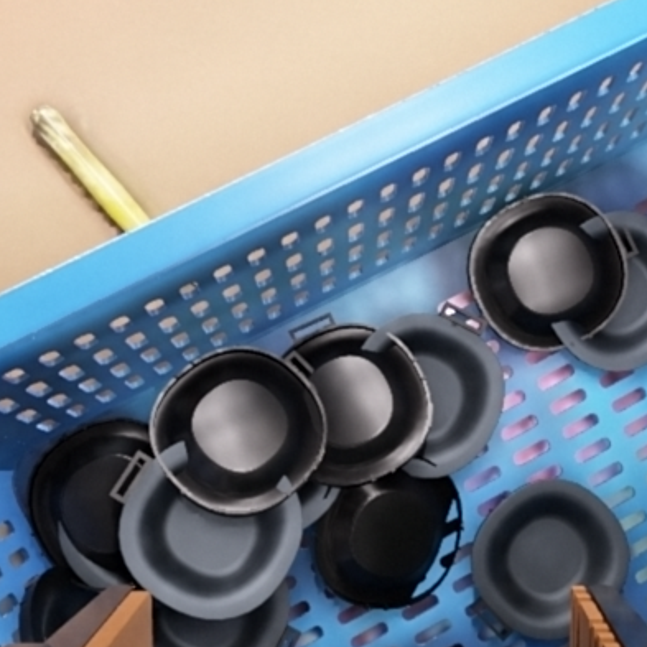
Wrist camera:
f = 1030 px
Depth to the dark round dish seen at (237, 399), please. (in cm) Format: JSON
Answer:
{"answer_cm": 37.8}
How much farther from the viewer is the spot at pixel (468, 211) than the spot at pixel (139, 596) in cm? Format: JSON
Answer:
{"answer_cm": 22.5}
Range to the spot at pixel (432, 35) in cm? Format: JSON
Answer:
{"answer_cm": 41.9}
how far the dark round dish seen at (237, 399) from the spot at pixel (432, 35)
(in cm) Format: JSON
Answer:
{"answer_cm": 16.7}
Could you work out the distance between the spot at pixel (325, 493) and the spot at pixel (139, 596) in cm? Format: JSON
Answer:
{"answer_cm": 22.5}
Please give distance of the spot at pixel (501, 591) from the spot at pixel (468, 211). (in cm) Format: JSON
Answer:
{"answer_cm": 14.9}
